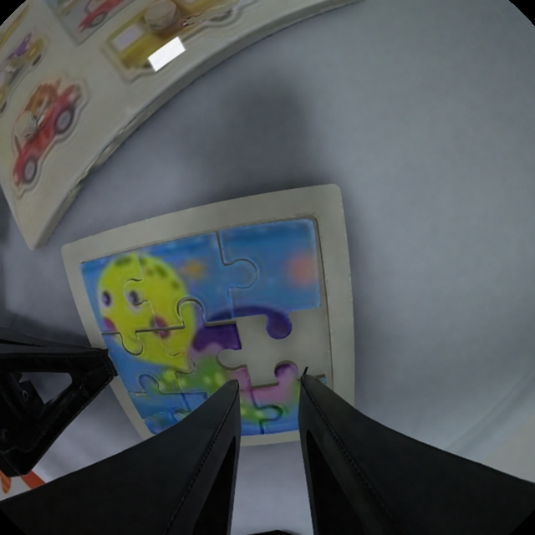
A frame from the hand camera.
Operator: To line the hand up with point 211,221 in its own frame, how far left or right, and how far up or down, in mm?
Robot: Left 18 mm, up 54 mm
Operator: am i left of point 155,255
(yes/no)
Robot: No
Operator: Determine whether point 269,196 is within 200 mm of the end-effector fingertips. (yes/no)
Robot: Yes
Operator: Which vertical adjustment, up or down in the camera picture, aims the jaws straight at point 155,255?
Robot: Up
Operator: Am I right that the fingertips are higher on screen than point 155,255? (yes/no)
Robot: No
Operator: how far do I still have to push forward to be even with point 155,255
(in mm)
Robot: 12 mm
